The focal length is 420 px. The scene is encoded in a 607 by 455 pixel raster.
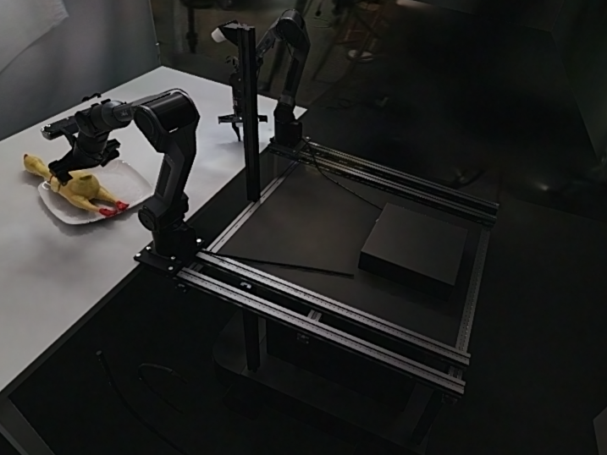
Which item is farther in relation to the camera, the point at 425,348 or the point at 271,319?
the point at 271,319

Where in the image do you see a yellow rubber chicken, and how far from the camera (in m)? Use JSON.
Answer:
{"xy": [78, 187], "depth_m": 1.207}

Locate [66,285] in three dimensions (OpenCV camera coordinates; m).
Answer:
(-0.515, 0.126, 1.063)

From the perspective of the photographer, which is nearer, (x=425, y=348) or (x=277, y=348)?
(x=425, y=348)

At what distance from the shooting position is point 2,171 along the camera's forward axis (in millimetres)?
1356

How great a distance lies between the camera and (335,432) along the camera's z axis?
147.8 centimetres

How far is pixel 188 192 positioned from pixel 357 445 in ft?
3.257

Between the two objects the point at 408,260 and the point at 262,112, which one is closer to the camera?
the point at 408,260

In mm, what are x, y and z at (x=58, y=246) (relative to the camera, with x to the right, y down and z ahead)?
(-577, 41, 1149)

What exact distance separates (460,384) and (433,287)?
25.4cm

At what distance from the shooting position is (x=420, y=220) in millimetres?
1199

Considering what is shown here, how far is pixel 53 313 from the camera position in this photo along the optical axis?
1.008 metres

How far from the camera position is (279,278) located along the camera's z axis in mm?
1097

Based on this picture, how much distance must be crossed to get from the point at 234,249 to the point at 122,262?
10.38 inches

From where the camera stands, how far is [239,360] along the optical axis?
5.104 feet

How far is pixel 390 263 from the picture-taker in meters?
1.083

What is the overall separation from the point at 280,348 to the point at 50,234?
725mm

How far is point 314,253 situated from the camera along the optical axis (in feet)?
3.911
